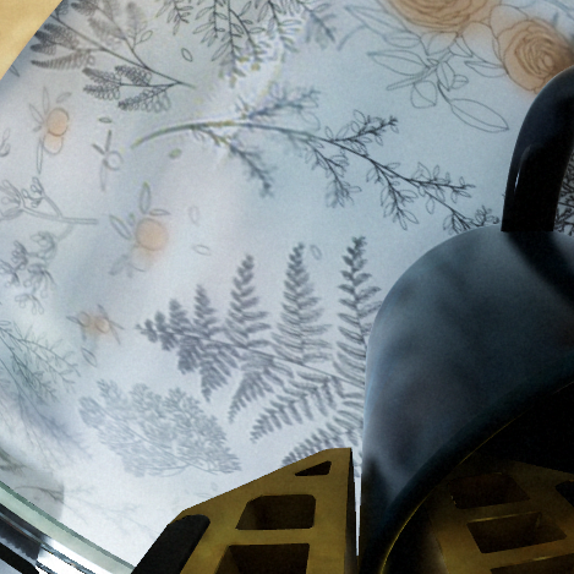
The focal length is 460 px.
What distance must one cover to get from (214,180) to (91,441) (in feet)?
0.433

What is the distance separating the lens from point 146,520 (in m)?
0.206

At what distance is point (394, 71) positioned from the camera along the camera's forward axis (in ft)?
0.431

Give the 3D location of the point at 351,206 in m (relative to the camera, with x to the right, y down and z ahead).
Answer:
(0.021, -0.026, 0.146)

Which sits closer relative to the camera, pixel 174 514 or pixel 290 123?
pixel 290 123

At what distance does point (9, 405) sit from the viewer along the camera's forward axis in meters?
0.195

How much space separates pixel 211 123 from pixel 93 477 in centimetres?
17.2

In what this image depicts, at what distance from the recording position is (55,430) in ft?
0.640

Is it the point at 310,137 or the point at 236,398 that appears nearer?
the point at 310,137

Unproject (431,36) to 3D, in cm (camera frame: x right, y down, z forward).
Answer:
(4.3, -8.0, 12.6)

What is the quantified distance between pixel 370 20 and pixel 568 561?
14.6cm

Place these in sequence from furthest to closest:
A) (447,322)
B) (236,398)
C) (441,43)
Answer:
(236,398)
(441,43)
(447,322)

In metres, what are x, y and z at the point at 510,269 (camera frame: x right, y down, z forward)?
(0.039, -0.004, 0.073)

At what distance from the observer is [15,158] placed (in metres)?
0.157

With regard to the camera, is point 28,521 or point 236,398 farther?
point 28,521

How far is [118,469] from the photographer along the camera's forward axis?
19.6 centimetres

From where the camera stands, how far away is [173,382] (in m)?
0.176

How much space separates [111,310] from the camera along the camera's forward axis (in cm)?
17.0

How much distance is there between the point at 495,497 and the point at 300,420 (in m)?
0.116

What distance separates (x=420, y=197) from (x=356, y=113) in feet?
0.111

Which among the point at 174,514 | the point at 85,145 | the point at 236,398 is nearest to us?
the point at 85,145

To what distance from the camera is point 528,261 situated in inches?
2.90

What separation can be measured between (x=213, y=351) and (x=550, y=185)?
0.126 meters
